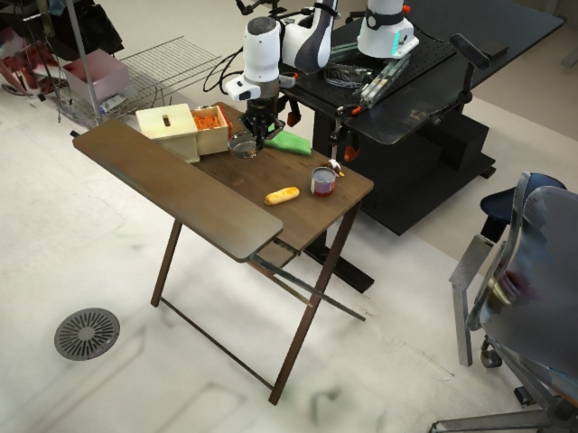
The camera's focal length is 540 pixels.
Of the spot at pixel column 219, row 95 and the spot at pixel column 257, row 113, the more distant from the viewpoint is the spot at pixel column 219, row 95.
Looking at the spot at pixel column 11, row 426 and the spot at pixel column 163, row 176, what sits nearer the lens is the spot at pixel column 163, row 176.
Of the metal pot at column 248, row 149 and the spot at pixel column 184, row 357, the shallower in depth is the metal pot at column 248, row 149.
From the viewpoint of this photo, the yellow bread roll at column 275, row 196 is 4.8 feet away.
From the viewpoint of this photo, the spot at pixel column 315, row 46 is 4.2 feet away.
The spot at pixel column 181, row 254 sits 7.4 feet from the camera.
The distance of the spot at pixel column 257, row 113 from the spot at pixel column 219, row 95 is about 6.2 feet.
